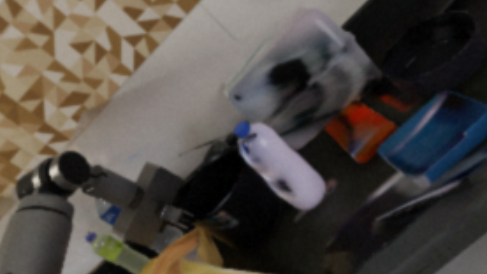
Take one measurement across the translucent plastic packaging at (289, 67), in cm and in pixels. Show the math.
Real size ≈ 26.6 cm
Edge pixels: (263, 42), (337, 115)
Size in the image = sqrt((337 - 263)^2 + (115 - 42)^2) = 104 px
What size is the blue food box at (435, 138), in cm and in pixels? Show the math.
Real size ≈ 16.4 cm
Edge pixels: (399, 171), (477, 102)
Size in the image = sqrt((477 - 399)^2 + (171 - 102)^2) = 104 px
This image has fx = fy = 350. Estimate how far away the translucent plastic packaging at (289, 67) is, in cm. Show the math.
Depth = focal length * real size / size in the image = 350 * 26.6 / 104 = 89.5 cm
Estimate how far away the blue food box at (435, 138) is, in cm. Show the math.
Depth = focal length * real size / size in the image = 350 * 16.4 / 104 = 55.2 cm
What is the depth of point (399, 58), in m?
0.802
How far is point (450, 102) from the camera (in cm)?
59.4
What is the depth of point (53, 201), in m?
0.512
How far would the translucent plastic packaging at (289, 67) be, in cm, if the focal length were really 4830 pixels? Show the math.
Depth = focal length * real size / size in the image = 4830 * 26.6 / 104 = 1235.4 cm
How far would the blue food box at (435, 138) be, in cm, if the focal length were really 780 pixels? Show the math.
Depth = focal length * real size / size in the image = 780 * 16.4 / 104 = 123.0 cm
